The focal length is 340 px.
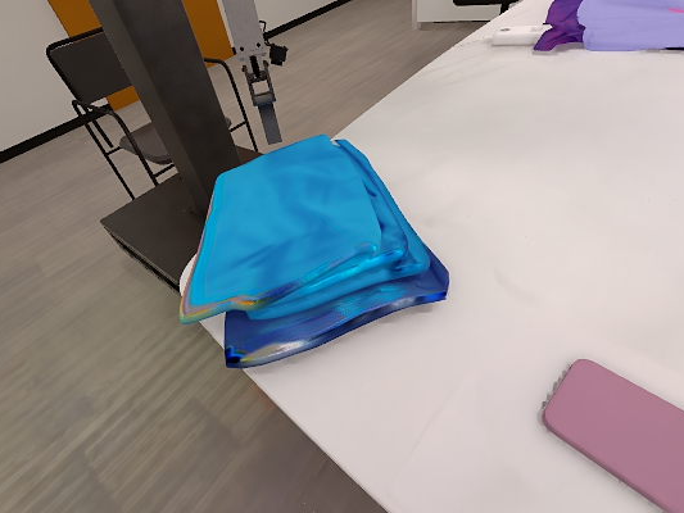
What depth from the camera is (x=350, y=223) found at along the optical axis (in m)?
0.373

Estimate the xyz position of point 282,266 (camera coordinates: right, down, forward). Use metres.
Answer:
(-0.061, 0.010, 0.346)

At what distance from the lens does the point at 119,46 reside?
2.322ft

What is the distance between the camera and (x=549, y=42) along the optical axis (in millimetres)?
821

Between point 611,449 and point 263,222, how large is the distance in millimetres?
373

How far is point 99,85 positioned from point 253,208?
1507mm

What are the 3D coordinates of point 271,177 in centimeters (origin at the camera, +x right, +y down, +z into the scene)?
(-10.4, -11.5, 49.4)

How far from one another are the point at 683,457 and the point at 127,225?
1.248m

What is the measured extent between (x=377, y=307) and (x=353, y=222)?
97mm

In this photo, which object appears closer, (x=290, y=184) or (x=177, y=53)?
(x=290, y=184)

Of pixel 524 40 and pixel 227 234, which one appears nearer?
pixel 227 234

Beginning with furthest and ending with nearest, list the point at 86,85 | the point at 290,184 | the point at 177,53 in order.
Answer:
the point at 86,85 > the point at 177,53 > the point at 290,184

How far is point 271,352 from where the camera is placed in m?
0.312

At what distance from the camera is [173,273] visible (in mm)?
874

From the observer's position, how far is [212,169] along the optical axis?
0.903 metres

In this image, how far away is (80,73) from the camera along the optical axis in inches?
52.96

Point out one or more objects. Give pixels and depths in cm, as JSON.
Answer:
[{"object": "white power bank", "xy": [528, 36], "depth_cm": 85.9}, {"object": "black chair", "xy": [80, 73], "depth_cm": 134.5}]

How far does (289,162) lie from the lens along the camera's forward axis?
516 millimetres
